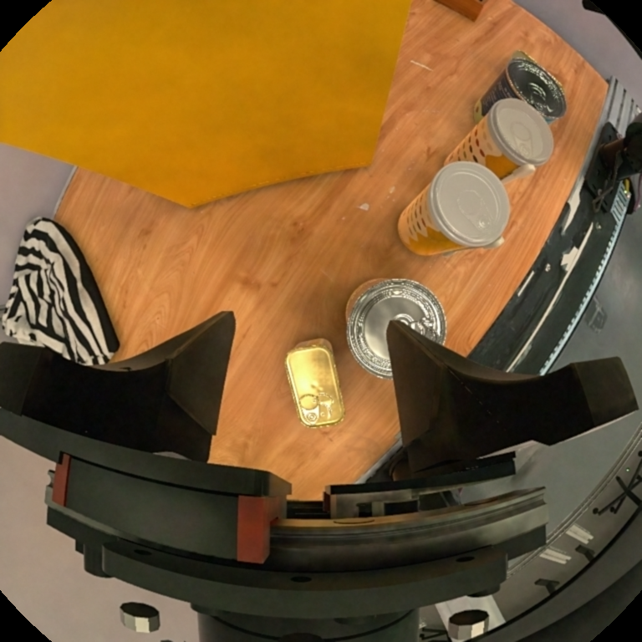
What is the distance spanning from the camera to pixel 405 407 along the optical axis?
12.2 centimetres

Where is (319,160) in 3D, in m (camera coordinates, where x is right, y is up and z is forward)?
(-0.001, 0.173, 0.277)

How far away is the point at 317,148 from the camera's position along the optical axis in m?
0.246

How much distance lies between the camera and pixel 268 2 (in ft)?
0.225

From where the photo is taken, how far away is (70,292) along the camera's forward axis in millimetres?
322

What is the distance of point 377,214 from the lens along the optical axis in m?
0.325

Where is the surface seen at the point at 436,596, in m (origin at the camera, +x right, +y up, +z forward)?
(0.012, -0.029, 0.019)

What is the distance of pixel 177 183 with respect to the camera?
0.817 feet

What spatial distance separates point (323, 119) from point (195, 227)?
9.01 inches

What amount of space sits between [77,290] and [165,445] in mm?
418

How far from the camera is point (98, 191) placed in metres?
0.344

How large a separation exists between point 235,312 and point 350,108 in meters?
0.268

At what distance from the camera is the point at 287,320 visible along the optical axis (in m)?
0.353

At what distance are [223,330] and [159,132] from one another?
0.156m

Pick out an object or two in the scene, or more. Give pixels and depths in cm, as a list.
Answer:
- gold-lidded sardine can (312, 379): 31.3 cm

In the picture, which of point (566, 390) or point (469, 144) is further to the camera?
point (469, 144)

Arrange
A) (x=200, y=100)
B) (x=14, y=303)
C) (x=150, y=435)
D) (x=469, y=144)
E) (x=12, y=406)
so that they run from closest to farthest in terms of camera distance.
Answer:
(x=12, y=406), (x=150, y=435), (x=200, y=100), (x=469, y=144), (x=14, y=303)

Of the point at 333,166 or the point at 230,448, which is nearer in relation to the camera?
the point at 333,166
